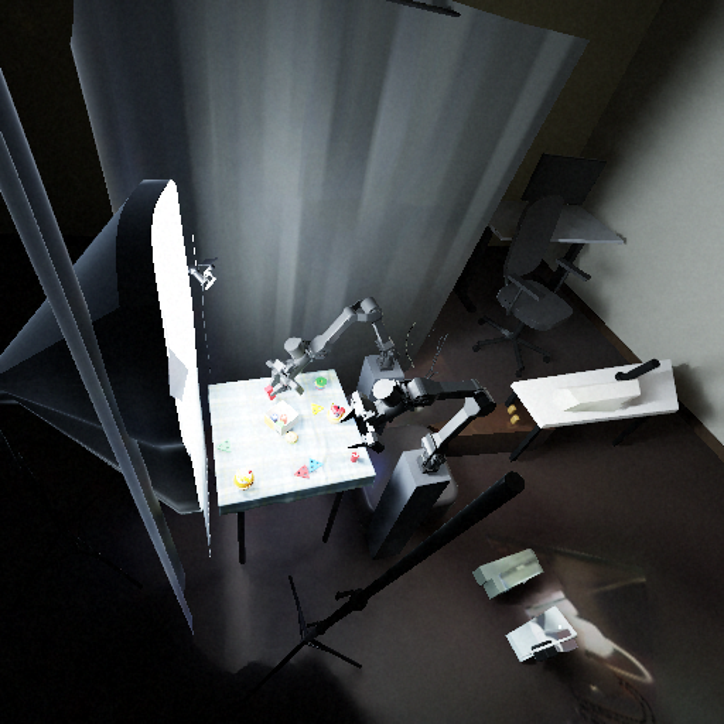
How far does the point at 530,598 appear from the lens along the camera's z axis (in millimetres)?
1985

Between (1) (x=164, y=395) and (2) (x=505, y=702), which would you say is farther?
(2) (x=505, y=702)

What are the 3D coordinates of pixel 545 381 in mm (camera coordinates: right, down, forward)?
(1097, 114, 2466)

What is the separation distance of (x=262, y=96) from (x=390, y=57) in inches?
16.75

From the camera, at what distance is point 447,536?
374 millimetres

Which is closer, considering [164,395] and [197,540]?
[164,395]

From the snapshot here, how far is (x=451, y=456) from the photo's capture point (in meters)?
2.464

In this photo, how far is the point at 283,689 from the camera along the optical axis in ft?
5.166

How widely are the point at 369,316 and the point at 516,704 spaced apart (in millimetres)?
1690

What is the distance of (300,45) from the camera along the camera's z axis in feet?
3.872

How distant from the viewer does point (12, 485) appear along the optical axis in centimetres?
189.0

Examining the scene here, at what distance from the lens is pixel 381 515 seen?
5.917 ft

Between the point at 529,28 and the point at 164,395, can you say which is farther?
the point at 529,28

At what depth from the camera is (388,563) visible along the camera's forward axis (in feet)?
6.468

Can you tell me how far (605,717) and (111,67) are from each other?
9.153 feet

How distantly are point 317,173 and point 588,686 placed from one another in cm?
238.1

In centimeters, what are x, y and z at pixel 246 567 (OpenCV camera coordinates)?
(-51.5, 92.0, 184.1)
